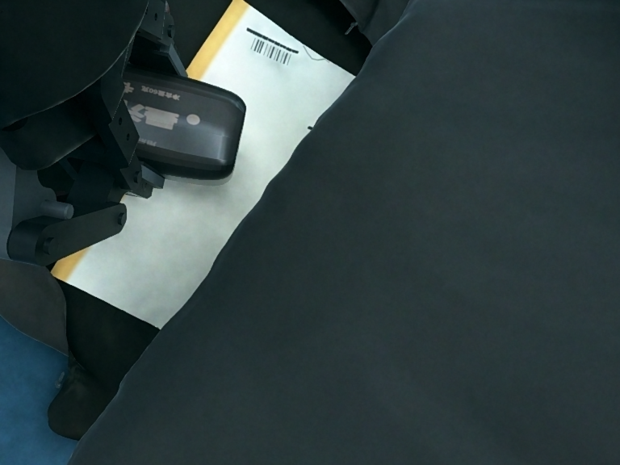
**Question:** Quick one: depth of the spot at (179,154) (centimetres)? Answer in a sentence.
**Answer:** The camera is separated from the spot at (179,154) by 19.9 cm.

**Question:** Need the farther of the spot at (390,115) and the spot at (497,169) from the camera. Answer in a sentence.
**Answer:** Depth comparison of the spot at (390,115) and the spot at (497,169): the farther is the spot at (390,115).

**Question:** How distant is the spot at (375,258) from the spot at (497,169) (centimetres)? Answer in a sentence.
**Answer:** The actual distance between the spot at (497,169) and the spot at (375,258) is close to 3.6 cm.

**Question:** Say the depth of the spot at (119,10). I need it in centimetres. Answer in a sentence.
**Answer:** The range from the camera to the spot at (119,10) is 8.6 cm.

**Question:** Of the spot at (577,180) and the spot at (197,158), which one is farther from the camera? Answer in a sentence.
**Answer:** When the spot at (197,158) and the spot at (577,180) are compared by camera distance, the farther is the spot at (197,158).

**Question:** How far is the spot at (375,258) from me, looking through this camera (centimetres)? Tell me briefly.
**Answer:** The spot at (375,258) is at a depth of 10.6 cm.

